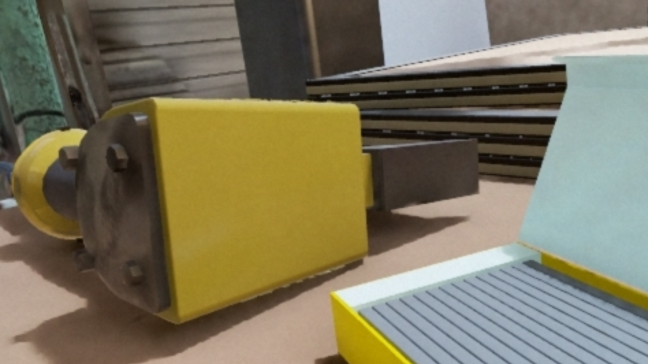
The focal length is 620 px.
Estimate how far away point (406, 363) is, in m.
0.130
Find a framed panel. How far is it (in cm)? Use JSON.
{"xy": [476, 95], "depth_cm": 38.2}
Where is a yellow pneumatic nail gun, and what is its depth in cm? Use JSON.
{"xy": [170, 242], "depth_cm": 17.9}
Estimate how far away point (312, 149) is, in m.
0.217
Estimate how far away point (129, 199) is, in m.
0.177
